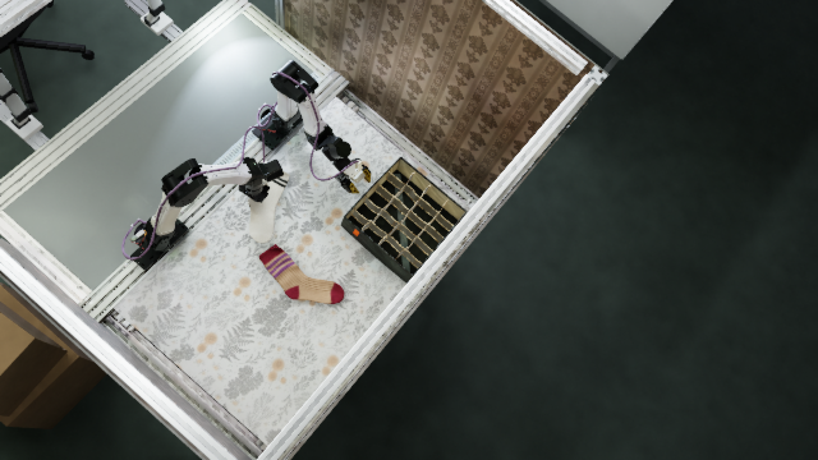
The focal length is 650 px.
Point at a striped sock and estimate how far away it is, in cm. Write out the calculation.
Position in the image: (289, 276)
Opposite edges: (258, 256), (332, 302)
Apparent size = sqrt((332 - 258)^2 + (302 - 256)^2) = 87 px
True size: about 30.4 cm
Depth = focal length * true size / apparent size = 650 * 30.4 / 87 = 227.1 cm
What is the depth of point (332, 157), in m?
2.25
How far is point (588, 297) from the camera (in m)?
3.27
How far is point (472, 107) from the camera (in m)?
2.11
